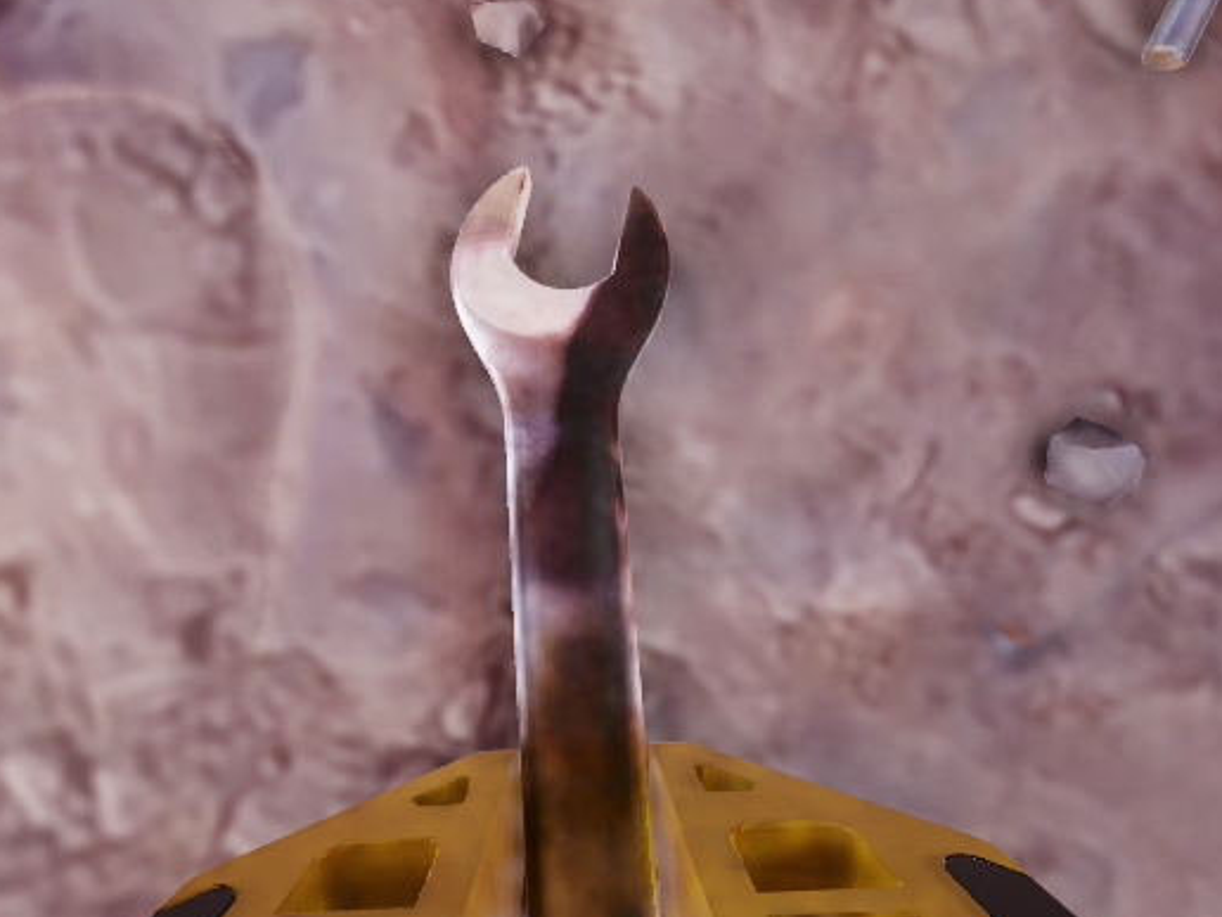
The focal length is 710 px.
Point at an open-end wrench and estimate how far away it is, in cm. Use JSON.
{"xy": [597, 702], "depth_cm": 8.5}
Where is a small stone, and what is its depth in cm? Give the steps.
Position in the image: (1090, 451)
Edges: (1077, 497), (1109, 429)
Span in pixels = √((1109 − 1077)² + (497 − 429)²) = 75 px
Actual span ≈ 1.1 cm
Distance from the camera = focal length × actual span / span in pixels = 710 × 1.1 / 75 = 10.4 cm
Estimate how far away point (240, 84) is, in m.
0.119
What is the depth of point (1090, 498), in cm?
10.7
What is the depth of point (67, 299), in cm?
11.9
